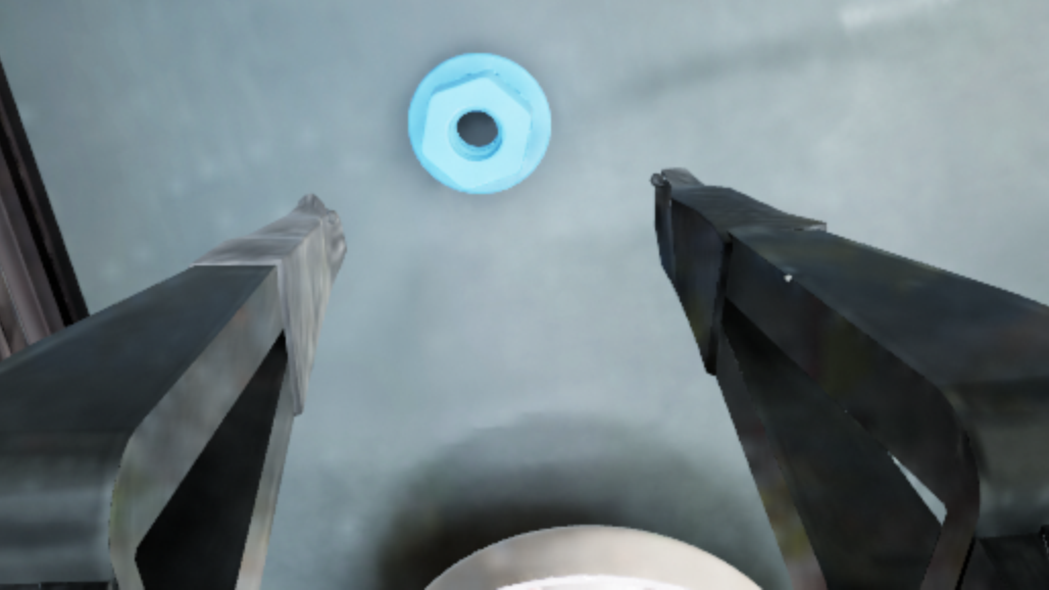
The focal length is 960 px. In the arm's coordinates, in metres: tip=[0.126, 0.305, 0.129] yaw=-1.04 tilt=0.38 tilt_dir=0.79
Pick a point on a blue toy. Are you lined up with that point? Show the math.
Blue toy: at (441, 96)
Spot straight below the gripper: (514, 113)
Gap right in the image: about -0.017 m
Gap up in the image: about 0.004 m
Image right, in the arm's axes = (cos(yaw), sin(yaw)) = (cos(-1.04), sin(-1.04)) = (0.506, -0.862)
Image up, in the arm's axes = (-sin(yaw), cos(yaw)) = (0.862, 0.506)
Move = gap right * image right + gap up * image up = -0.017 * (0.506, -0.862) + 0.004 * (0.862, 0.506) = (-0.005, 0.017) m
Goal = tip + move = (0.126, 0.305) + (-0.005, 0.017) = (0.121, 0.322) m
Length of the move = sqrt((-0.005)^2 + 0.017^2) = 0.018 m
Lined up (within 0.02 m)? 0.018 < 0.02, so yes
